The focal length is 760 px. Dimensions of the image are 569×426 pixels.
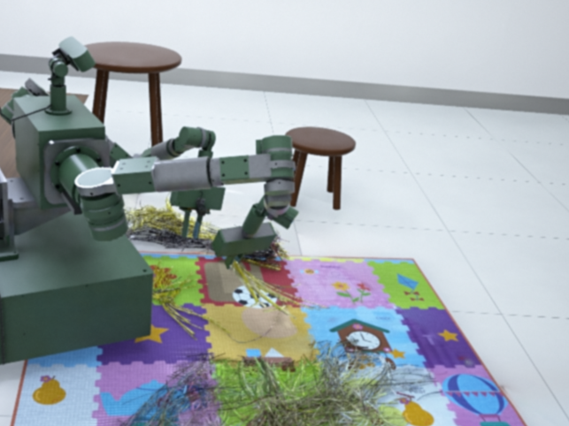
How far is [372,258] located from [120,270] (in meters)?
1.054

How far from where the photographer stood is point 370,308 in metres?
2.365

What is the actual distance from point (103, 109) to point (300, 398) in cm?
192.8

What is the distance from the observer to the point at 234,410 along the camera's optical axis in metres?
1.827

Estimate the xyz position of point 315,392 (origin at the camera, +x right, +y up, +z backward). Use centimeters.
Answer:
(7.8, -45.3, -191.4)

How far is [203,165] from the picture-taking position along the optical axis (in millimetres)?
1546

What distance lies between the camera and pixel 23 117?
179.0 cm

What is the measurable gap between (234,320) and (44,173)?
73.7 centimetres

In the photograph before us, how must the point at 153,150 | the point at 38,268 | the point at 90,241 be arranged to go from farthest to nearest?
the point at 153,150 > the point at 90,241 > the point at 38,268

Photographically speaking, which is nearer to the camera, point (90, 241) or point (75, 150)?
point (75, 150)

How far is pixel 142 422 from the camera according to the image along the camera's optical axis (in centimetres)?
175.5

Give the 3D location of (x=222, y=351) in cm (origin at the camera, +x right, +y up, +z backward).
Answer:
(-16.8, -37.7, -205.6)

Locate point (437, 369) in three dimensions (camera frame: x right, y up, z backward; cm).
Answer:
(41.7, -42.9, -210.5)

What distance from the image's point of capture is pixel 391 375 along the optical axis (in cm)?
202.0

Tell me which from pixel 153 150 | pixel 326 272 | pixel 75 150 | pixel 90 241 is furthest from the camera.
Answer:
pixel 326 272

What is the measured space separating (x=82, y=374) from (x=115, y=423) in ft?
0.682

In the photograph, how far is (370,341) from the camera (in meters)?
2.192

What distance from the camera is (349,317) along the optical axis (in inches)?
90.43

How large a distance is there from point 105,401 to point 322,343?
0.648 m

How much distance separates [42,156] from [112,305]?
0.410 meters

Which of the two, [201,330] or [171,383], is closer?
[171,383]

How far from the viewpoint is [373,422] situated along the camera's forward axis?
1.840 m

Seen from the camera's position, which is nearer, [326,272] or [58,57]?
[58,57]
